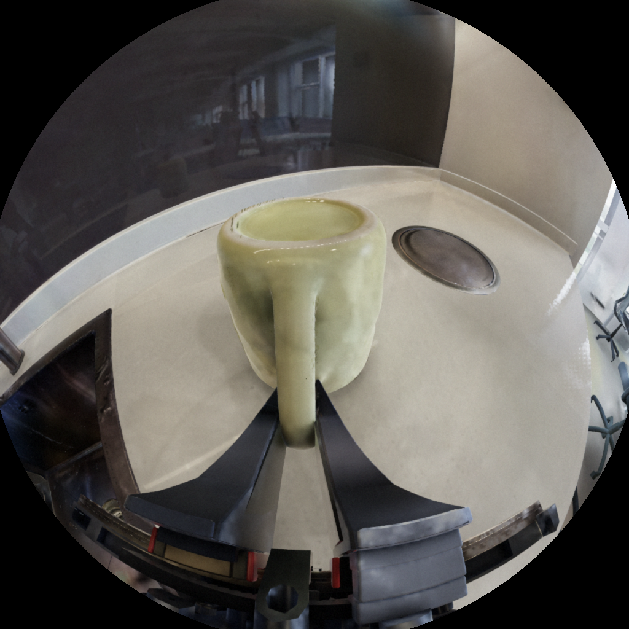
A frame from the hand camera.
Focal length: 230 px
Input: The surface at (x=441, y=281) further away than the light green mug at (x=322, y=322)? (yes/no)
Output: Yes
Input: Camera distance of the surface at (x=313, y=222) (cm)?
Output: It's roughly 9.6 cm from the lens.
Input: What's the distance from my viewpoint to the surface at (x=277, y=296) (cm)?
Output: The depth is 7.4 cm.
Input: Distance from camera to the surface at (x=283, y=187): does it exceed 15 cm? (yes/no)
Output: Yes
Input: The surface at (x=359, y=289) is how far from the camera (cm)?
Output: Estimated at 8.6 cm.
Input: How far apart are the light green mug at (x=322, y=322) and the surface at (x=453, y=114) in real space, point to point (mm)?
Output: About 984 mm.
